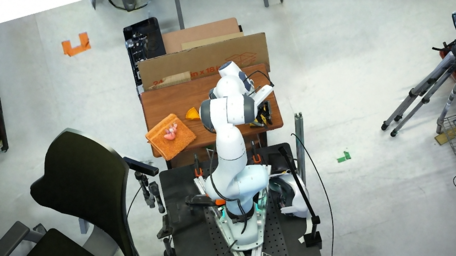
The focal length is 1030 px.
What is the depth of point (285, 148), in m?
4.603
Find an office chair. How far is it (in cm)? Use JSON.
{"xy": [92, 196], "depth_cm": 442.5}
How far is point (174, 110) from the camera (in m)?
4.720
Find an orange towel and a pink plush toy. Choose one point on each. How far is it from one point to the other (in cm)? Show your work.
Orange towel: at (170, 150), depth ≈ 459.1 cm
Pink plush toy: at (170, 137), depth ≈ 459.3 cm
Difference in the image plane ≈ 5.8 cm
Depth difference = 459.3 − 459.1 = 0.2 cm
Distance = √(difference in the image plane² + depth difference²) = √(5.8² + 0.2²) = 5.8 cm
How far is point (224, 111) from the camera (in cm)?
386.9
